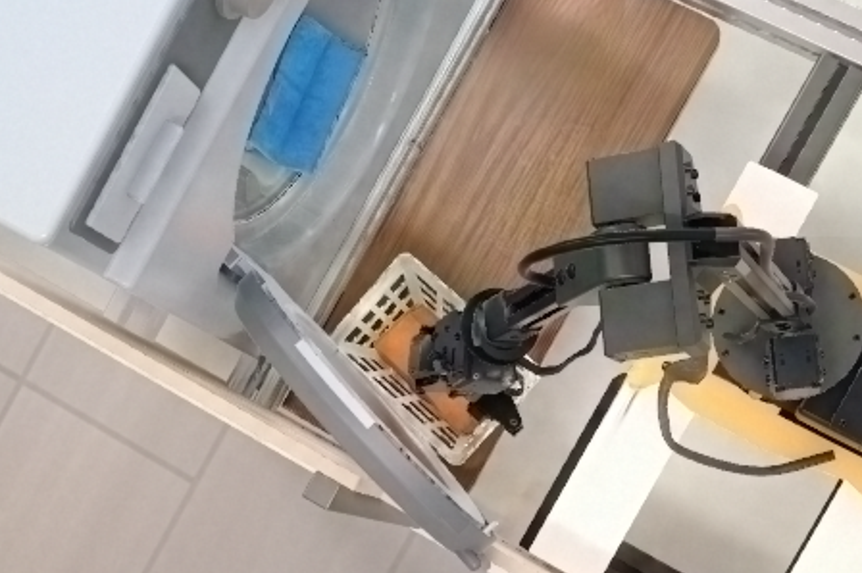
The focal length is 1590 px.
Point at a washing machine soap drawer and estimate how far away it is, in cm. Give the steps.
Position in the image: (174, 106)
Edge pixels: (103, 234), (186, 78)
Size in pixels = √((186 - 103)² + (234 - 78)²) = 177 px
Physical size ≈ 9.9 cm
Distance from the camera = focal length × physical size / size in pixels = 1590 × 9.9 / 177 = 88.9 cm
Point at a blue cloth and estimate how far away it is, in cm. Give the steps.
Position in the image: (316, 106)
Edge pixels: (275, 163), (331, 34)
Size in pixels = √((331 - 275)² + (163 - 34)²) = 141 px
Physical size ≈ 10.5 cm
Distance from the camera = focal length × physical size / size in pixels = 1590 × 10.5 / 141 = 118.4 cm
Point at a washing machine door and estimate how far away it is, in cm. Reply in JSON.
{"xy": [403, 479], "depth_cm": 96.7}
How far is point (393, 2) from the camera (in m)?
1.185
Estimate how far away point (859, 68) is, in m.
1.205
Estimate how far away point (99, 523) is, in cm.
226.6
